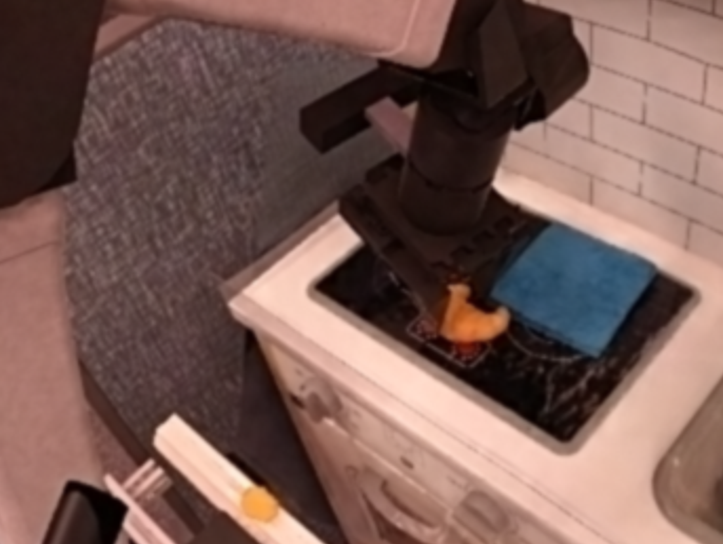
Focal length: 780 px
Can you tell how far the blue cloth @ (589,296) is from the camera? Approximately 0.594m
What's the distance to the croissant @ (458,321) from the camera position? Approximately 0.580m
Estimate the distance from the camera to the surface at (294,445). Approximately 0.980m
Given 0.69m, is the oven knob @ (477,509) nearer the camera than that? Yes
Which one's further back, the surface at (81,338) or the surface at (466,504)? The surface at (81,338)
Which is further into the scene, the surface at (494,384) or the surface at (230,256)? The surface at (230,256)
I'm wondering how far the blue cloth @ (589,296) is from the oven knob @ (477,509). Approximately 0.188m
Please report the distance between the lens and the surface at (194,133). Approximately 0.685m
